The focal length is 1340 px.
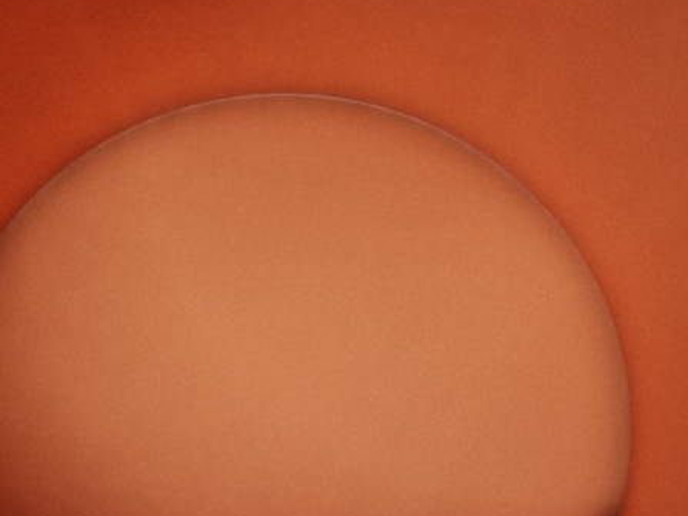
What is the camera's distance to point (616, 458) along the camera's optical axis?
83mm

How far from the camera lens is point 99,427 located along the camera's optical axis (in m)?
0.08

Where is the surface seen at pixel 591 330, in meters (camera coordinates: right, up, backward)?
(0.016, -0.005, -0.086)

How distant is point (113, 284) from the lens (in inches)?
3.41

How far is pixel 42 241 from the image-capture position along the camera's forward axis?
0.287 ft

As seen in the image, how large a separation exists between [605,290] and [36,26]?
3.9 centimetres

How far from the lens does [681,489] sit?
0.07 m

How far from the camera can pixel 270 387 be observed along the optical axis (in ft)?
0.28

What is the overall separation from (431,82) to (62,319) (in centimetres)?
2.8

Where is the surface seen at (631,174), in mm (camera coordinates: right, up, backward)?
(17, 5, -78)

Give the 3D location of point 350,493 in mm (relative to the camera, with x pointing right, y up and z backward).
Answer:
(0, -14, -82)

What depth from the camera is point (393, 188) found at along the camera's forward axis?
0.294 ft

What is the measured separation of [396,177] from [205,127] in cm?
1.3

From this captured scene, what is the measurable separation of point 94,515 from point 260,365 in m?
0.01

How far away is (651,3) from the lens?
6.8 cm

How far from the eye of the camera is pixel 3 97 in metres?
0.08

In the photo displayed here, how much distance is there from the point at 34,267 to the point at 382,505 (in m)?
0.03
